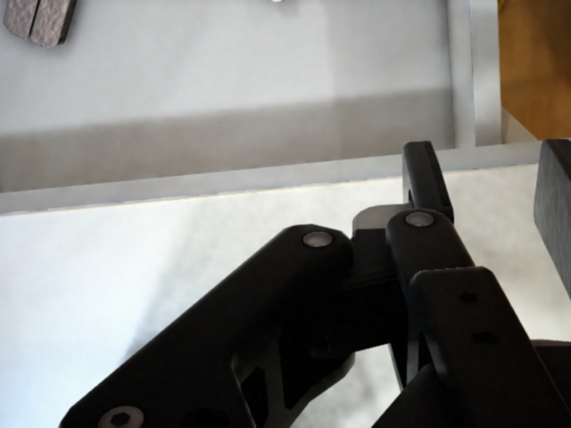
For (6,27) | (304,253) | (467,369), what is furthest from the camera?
(6,27)

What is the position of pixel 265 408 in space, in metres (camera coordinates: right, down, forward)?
(-0.003, 0.030, 0.107)

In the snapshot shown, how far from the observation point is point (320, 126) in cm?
40.9

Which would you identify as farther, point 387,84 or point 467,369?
point 387,84

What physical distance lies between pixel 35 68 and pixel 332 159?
0.603 ft

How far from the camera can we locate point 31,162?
0.432m

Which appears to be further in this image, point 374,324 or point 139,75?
point 139,75

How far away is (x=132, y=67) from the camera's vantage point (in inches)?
15.97

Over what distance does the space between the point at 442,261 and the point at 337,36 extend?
0.991 ft

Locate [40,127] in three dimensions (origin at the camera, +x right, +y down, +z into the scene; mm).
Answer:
(-149, -52, 423)

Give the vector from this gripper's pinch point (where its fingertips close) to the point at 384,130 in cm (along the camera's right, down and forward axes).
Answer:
(1.1, -4.1, 24.2)

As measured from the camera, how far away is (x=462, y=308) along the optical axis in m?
0.090

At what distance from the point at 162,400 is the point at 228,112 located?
1.103ft

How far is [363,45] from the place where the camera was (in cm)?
39.0

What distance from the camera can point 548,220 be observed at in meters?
0.153

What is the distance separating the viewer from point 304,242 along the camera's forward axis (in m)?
0.116

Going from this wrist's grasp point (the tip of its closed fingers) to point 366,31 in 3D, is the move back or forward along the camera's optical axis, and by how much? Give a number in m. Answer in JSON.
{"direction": "forward", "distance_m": 0.223}

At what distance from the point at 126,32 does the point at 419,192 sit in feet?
1.000

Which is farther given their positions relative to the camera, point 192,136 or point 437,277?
point 192,136

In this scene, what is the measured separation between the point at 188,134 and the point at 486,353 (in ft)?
1.153

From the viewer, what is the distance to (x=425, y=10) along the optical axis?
1.249ft

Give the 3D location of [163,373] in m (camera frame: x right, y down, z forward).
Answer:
(-0.016, 0.021, 0.090)

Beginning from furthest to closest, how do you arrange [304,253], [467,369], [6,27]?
1. [6,27]
2. [304,253]
3. [467,369]

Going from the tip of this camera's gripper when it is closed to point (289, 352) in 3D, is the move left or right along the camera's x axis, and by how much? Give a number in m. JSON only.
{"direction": "left", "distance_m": 0.047}

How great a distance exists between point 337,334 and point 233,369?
0.032 metres

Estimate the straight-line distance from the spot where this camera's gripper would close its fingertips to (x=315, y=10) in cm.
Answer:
24.8

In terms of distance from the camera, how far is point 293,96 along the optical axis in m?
0.404
